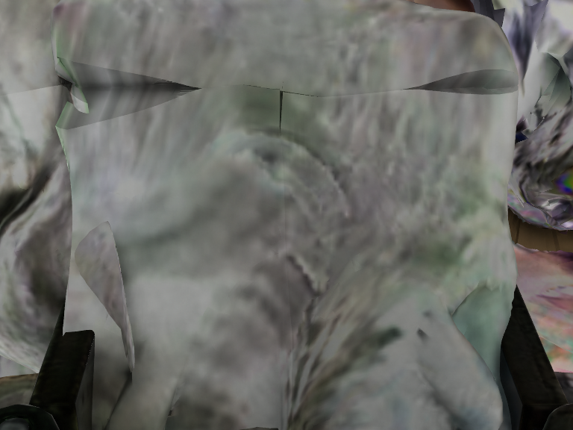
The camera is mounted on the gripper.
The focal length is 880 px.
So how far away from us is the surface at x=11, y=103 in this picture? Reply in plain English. From the viewpoint of this photo, the surface at x=11, y=103 is 16.3 cm away.
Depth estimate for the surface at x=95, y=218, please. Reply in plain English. The surface at x=95, y=218 sits 15.2 cm from the camera.
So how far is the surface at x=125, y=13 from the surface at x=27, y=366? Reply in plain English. The direct distance between the surface at x=125, y=13 and the surface at x=27, y=366 works out to 7.0 cm.
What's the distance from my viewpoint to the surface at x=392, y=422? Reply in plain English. In this image, the depth of the surface at x=392, y=422 is roughly 13.7 cm.
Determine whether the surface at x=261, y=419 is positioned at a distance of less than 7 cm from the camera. no
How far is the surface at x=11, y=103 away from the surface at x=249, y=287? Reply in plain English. In the real scene, the surface at x=11, y=103 and the surface at x=249, y=287 are separated by 5.7 cm, point to point.
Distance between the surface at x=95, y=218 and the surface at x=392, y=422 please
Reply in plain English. Measured point to point, the surface at x=95, y=218 and the surface at x=392, y=422 are 6.1 cm apart.
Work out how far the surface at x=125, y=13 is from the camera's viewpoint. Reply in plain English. From the viewpoint of this photo, the surface at x=125, y=13 is 15.0 cm away.
